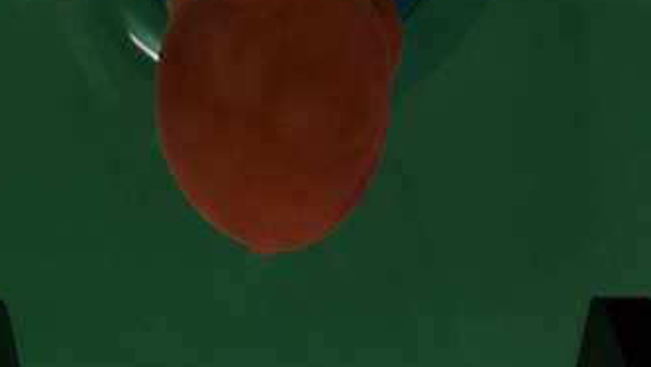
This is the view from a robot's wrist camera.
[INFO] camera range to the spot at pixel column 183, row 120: 15.3 centimeters.
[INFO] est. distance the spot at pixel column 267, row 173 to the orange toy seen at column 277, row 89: 1.3 centimeters.
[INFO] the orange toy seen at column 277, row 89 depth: 14.5 centimeters.
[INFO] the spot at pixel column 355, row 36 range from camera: 15.1 centimeters.
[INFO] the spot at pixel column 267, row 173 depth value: 15.1 centimeters.
